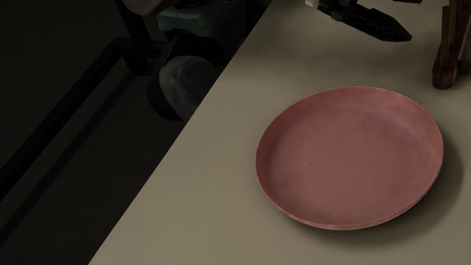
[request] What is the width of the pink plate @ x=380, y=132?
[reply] 19.2 cm
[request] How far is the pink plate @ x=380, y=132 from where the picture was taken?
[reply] 65.8 cm
